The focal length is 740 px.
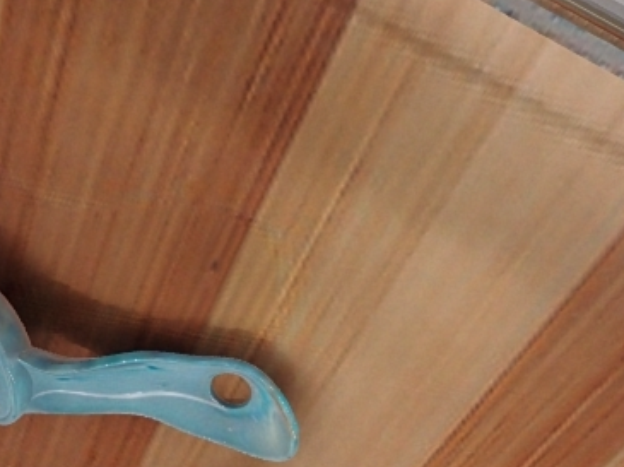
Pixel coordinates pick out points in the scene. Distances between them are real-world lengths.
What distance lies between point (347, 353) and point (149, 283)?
46mm

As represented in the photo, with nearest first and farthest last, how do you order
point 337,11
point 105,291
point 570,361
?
point 337,11 → point 570,361 → point 105,291

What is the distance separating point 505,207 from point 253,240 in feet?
0.165

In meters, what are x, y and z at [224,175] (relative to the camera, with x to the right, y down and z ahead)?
(-0.017, -0.011, 0.145)

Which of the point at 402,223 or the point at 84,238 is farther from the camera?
the point at 84,238

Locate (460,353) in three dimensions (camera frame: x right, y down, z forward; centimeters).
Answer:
(3.0, 2.4, 15.1)

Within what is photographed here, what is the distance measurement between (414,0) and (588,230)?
0.050 metres

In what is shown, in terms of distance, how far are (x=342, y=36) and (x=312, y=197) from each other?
0.032 metres

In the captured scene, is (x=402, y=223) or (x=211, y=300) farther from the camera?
(x=211, y=300)

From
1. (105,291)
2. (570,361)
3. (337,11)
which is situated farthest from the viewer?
(105,291)

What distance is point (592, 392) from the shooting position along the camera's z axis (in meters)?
0.147

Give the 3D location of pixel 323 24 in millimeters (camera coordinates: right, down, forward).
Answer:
(2, -35, 125)

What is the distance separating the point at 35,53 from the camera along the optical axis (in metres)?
0.143

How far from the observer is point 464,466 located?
0.543 feet

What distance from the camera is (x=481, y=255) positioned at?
0.138 meters

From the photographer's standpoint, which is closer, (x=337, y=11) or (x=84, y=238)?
(x=337, y=11)

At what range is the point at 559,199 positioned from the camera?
12.8 centimetres

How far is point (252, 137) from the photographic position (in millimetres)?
139

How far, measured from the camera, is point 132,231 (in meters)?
0.158

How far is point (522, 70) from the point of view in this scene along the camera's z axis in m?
0.119

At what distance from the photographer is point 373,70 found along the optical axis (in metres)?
0.126

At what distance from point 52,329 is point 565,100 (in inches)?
5.00
